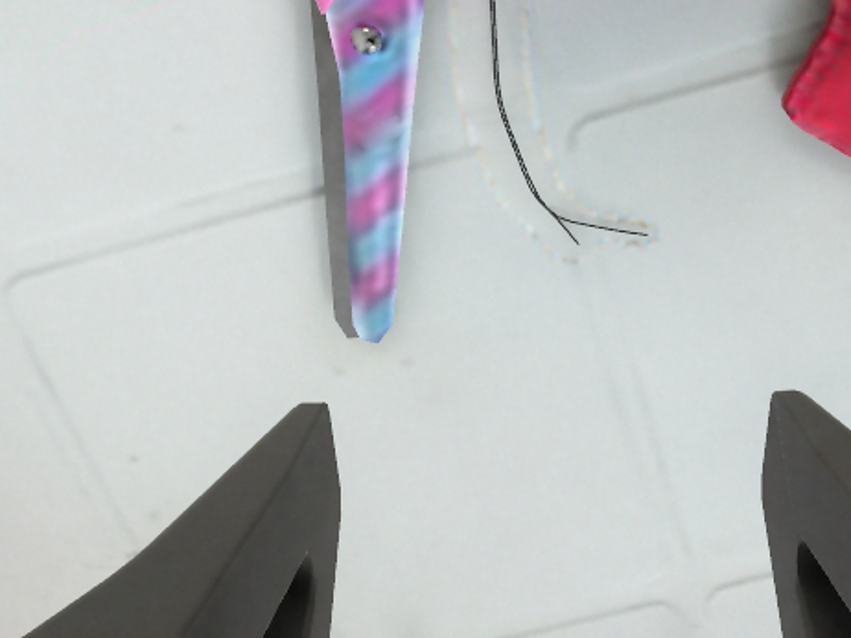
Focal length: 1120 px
### What's the distance from the claw tips to the pink scissors?
7.2 cm

### Relative to my gripper, is the spot at (347,214) on the left or the right?
left

### What left-right shift would put the TCP in line with the spot at (356,126)?
left 2.7 cm

### how far forward along the gripper's pointing direction is the spot at (356,126) relative to the finger tips
6.3 cm

### Give the along-axis distance from the fingertip plane to the spot at (347,214).
6.1 cm

